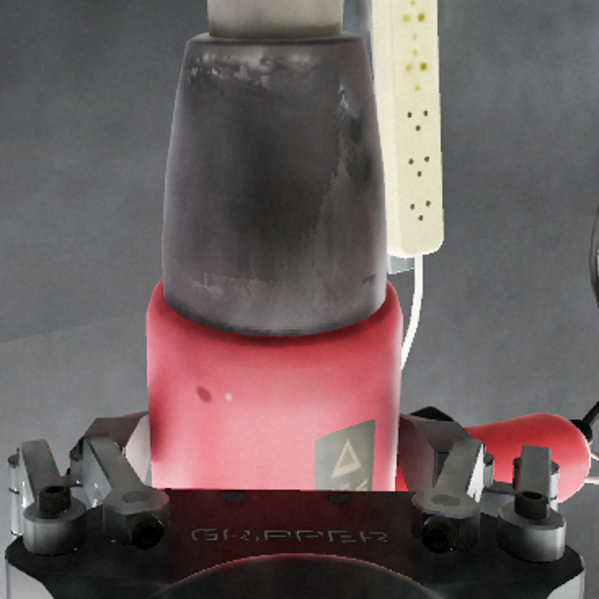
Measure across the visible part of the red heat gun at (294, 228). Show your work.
Actual size ≈ 5.5 cm
Edge pixels: (163, 232), (386, 226)
Size in pixels = √((386 - 163)² + (232 - 226)²) = 223 px
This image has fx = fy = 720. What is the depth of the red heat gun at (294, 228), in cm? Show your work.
Depth = focal length · actual size / size in pixels = 720 · 5.5 / 223 = 17.8 cm
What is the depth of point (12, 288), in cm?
58.1
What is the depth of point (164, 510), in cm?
12.0
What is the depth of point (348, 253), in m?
0.170
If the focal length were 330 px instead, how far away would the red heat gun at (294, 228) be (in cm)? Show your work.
Depth = focal length · actual size / size in pixels = 330 · 5.5 / 223 = 8.1 cm
